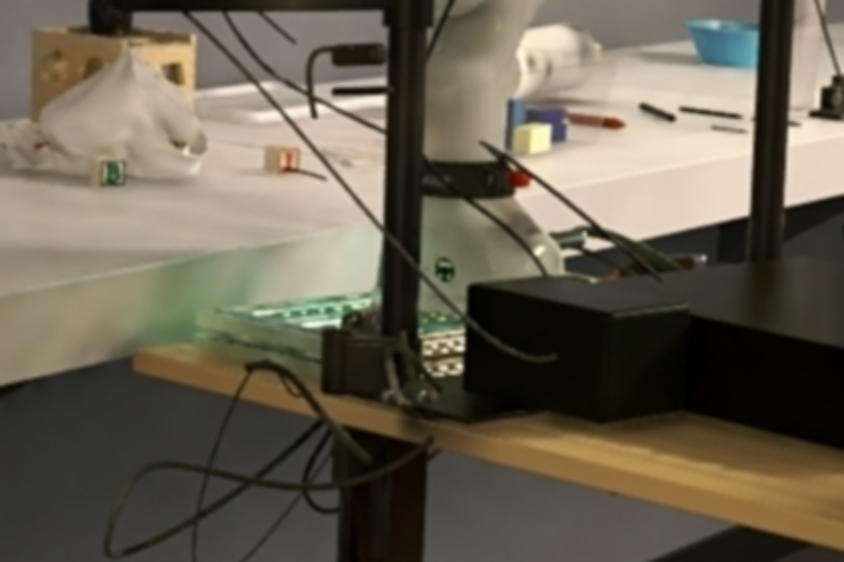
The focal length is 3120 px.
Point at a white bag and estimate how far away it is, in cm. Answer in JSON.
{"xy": [90, 120], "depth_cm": 351.1}
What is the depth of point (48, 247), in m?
3.075
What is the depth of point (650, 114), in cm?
444.1
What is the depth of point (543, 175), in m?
3.768
